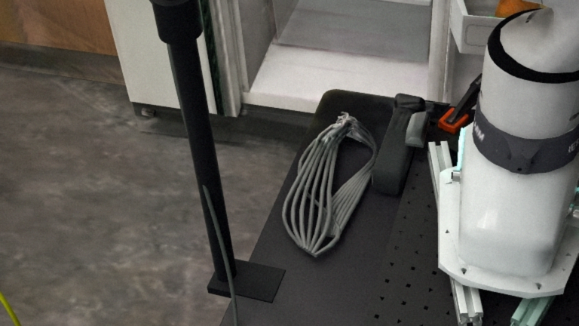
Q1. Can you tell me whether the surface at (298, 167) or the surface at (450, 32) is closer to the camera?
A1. the surface at (298, 167)

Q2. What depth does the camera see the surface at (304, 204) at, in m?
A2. 1.04 meters

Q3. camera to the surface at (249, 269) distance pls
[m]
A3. 1.00 meters

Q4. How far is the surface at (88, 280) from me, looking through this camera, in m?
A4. 2.00 meters

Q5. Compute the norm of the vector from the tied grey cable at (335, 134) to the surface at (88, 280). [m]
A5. 1.09 meters

